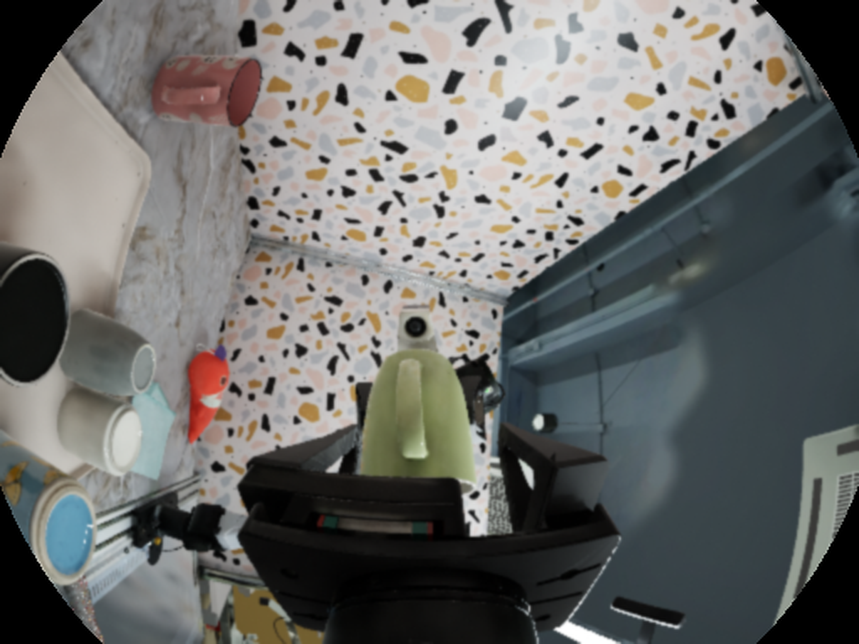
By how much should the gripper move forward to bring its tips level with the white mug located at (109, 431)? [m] 0.008 metres
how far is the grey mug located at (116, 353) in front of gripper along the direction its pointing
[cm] 3.4 centimetres
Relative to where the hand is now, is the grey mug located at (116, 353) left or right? left
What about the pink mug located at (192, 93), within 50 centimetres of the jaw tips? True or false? true
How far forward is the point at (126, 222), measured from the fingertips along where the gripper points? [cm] 11.9 centimetres
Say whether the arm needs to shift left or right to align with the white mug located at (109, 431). left
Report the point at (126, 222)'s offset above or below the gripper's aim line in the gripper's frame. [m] up: 0.158 metres
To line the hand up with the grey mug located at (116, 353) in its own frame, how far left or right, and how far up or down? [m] left: 0.288 metres, up: 0.026 metres
